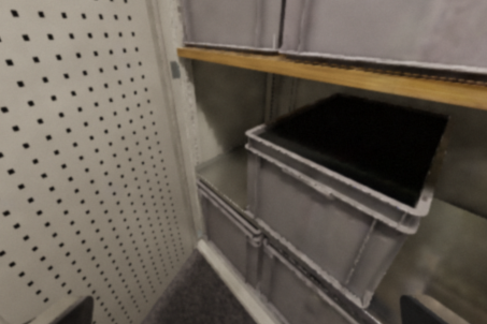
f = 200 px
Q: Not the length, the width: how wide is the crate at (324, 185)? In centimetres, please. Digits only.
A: 39.2
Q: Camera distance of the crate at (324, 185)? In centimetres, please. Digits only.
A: 43.3
